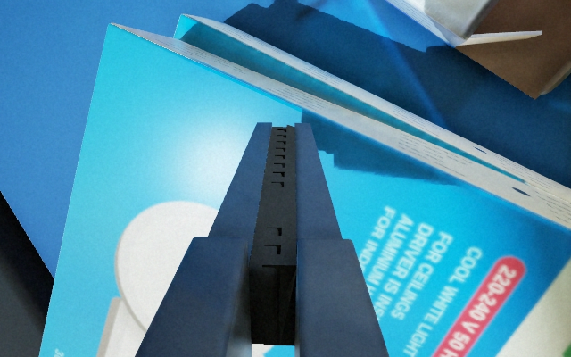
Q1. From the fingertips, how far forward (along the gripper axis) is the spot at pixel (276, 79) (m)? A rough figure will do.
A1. 0.06

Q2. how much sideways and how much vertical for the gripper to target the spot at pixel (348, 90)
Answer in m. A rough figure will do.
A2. right: 0.02 and up: 0.00

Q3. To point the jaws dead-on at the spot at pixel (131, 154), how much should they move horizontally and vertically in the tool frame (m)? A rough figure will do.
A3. left: 0.05 and down: 0.01

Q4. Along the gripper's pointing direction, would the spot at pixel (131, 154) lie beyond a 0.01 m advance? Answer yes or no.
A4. Yes.

